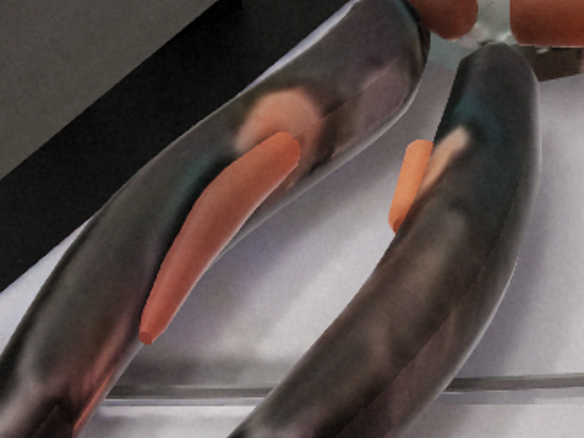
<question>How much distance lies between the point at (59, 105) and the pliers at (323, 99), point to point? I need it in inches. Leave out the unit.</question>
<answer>2.2</answer>
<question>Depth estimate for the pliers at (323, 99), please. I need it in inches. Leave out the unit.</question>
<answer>14.6</answer>
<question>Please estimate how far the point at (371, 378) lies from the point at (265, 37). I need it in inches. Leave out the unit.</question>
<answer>36.8</answer>
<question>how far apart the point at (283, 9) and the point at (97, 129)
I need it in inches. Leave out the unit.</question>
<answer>4.8</answer>
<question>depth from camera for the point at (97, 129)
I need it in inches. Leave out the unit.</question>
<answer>47.6</answer>
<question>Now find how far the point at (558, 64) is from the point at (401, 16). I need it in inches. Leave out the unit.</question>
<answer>1.0</answer>
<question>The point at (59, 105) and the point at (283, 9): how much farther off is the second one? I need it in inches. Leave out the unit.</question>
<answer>33.9</answer>
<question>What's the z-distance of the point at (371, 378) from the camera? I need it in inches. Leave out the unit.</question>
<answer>12.7</answer>
